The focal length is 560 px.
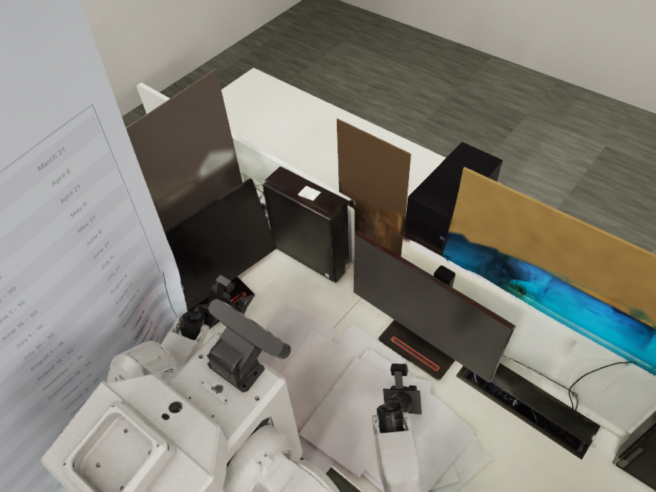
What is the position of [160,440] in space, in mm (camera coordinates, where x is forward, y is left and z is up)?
(847, 258, -300)

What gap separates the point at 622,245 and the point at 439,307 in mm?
468

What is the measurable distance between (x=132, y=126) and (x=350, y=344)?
0.937 meters

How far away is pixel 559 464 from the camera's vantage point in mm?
1531

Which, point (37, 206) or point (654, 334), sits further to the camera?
point (654, 334)

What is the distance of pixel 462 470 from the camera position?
5.010 ft

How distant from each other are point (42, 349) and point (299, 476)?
23.23 inches

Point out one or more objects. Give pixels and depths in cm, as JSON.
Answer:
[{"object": "white paper", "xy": [312, 357], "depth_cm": 175.6}]

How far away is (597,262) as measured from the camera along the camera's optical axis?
4.291 feet

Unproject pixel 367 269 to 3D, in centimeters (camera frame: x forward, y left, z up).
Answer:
(162.6, -11.6, -6.9)

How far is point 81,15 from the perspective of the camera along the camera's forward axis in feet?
2.791

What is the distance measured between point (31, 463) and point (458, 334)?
1.129 meters

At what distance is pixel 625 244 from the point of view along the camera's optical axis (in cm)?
122.1

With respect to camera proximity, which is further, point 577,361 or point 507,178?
point 507,178

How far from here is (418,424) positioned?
62.83 inches

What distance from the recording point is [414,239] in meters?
1.688

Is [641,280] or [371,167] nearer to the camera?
[641,280]

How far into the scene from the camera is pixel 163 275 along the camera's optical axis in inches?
56.05
